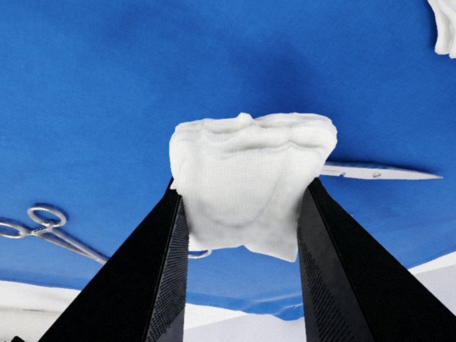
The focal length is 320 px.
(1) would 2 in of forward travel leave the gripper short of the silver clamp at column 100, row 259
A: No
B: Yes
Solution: B
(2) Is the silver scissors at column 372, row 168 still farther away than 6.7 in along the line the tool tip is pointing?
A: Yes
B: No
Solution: B
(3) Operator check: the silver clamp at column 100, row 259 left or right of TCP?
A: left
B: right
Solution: A
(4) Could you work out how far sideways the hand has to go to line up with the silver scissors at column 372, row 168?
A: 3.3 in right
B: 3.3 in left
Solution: A
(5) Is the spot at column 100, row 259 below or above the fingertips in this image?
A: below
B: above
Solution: A
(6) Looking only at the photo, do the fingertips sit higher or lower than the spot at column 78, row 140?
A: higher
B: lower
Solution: B
